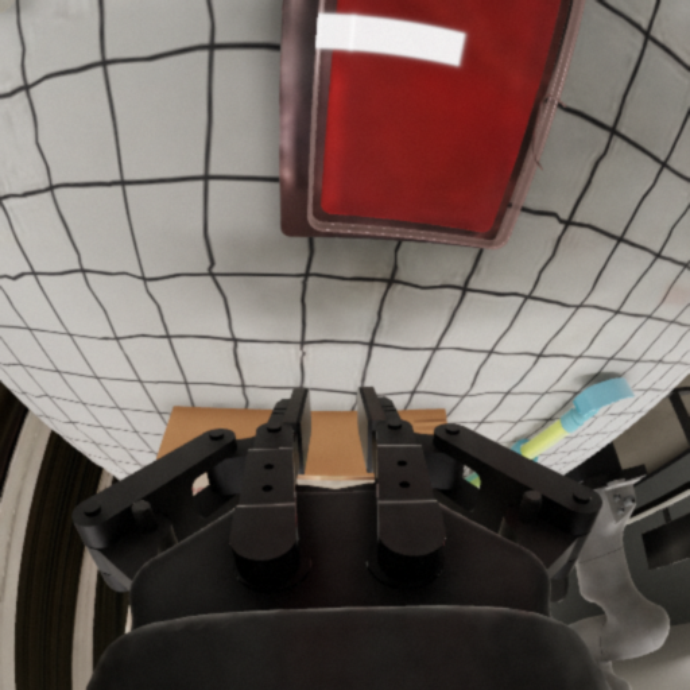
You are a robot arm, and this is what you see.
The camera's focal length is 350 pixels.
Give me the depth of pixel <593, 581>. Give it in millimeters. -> 458 millimeters
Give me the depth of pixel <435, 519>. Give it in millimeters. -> 59 millimeters
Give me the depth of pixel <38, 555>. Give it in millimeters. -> 386 millimeters
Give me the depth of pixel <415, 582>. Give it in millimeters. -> 52 millimeters
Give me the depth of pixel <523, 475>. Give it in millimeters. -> 81 millimeters
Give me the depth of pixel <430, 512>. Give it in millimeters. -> 61 millimeters
